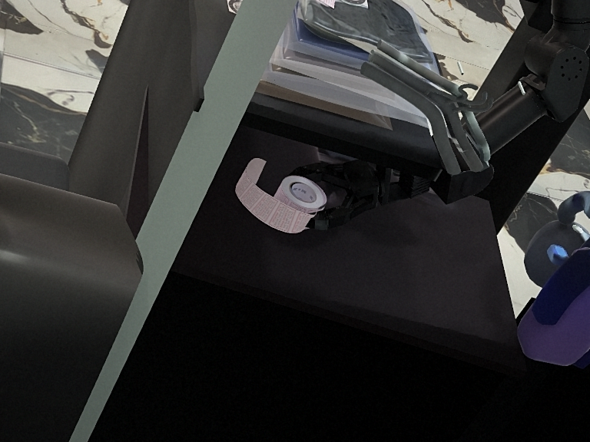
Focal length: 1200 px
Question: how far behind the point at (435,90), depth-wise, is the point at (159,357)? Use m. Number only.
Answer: 0.3

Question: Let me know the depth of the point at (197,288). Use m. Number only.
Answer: 2.0

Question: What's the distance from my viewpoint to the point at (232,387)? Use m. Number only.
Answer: 2.2

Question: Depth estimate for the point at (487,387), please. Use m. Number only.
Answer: 2.2

